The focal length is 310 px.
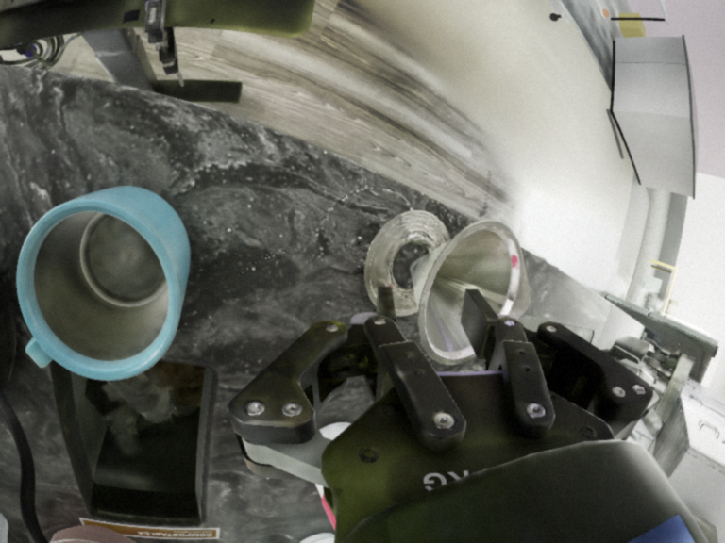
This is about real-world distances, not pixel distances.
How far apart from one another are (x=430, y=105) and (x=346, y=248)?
124.5 centimetres

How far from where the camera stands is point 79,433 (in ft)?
0.66

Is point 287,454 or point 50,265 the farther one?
point 50,265

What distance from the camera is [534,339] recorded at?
0.380 feet

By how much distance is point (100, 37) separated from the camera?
0.892 ft

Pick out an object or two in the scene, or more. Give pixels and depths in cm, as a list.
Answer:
- light blue cup [126,319]: 14.8 cm

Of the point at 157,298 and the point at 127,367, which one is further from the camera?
the point at 157,298

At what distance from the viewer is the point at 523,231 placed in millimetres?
1793

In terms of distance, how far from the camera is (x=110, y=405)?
1.143ft

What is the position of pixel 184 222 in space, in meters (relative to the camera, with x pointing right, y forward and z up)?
(-0.116, 0.180, 0.032)

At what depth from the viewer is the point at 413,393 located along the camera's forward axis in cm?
7.6

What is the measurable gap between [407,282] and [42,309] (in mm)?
271

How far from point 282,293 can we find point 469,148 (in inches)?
56.63

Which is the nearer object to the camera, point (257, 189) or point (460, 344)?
point (257, 189)

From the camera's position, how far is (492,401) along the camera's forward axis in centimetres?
8.0

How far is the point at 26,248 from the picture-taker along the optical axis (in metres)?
0.07

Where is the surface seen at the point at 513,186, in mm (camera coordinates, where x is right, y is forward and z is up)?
(872, 1627, 495)

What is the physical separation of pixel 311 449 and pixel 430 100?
1.42 metres
